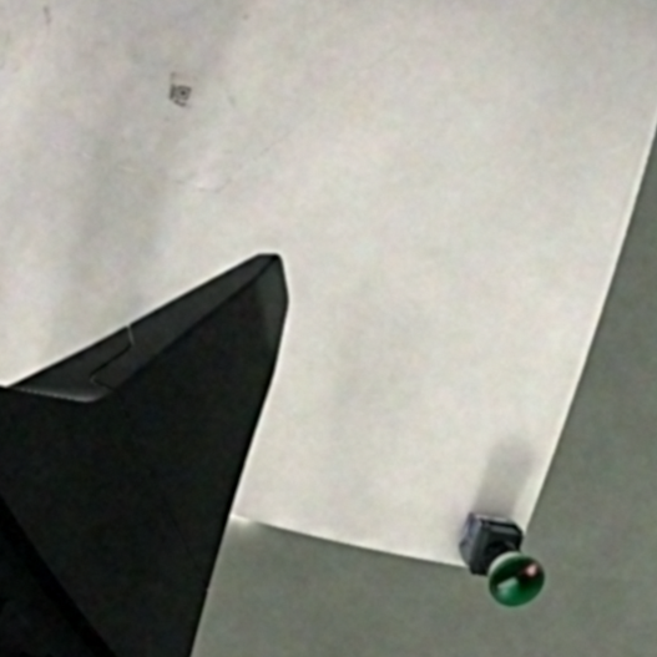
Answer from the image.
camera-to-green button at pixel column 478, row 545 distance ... 0.44 metres
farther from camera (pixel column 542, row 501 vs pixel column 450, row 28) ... Pixel column 542, row 501
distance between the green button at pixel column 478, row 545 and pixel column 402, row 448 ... 0.09 metres
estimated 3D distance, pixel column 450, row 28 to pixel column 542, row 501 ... 1.16 metres
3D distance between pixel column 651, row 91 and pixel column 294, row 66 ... 0.27 metres
